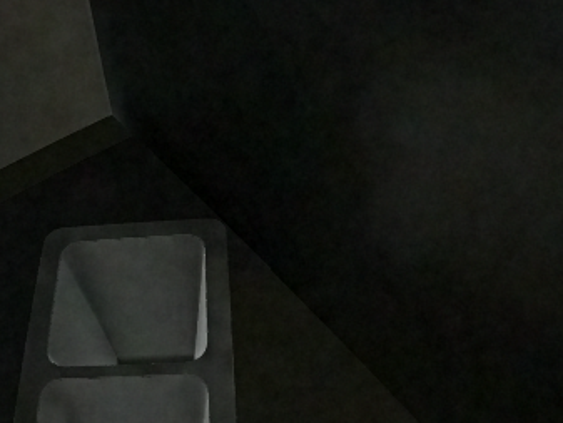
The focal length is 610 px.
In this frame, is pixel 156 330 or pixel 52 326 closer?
pixel 52 326

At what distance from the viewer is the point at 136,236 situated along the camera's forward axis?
0.161m

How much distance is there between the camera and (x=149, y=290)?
17.4cm

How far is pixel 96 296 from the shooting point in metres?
0.173

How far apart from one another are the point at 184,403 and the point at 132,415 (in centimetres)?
1.4

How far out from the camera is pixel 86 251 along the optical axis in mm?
162

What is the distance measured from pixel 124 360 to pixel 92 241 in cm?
5.3

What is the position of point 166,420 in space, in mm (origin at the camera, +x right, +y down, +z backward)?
(-29, 53, -144)

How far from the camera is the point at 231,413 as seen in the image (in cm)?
12.6

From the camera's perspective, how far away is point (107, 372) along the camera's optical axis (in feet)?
0.432

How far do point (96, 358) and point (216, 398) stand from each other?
0.059 meters

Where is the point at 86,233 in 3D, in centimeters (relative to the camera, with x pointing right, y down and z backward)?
(-5.4, 0.6, -16.1)

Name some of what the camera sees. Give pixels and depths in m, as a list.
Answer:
- tray [119, 361]: 0.192 m

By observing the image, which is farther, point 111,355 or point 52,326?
point 111,355

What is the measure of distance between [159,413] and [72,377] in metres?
0.025

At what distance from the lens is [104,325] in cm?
18.1

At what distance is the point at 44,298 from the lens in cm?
14.5
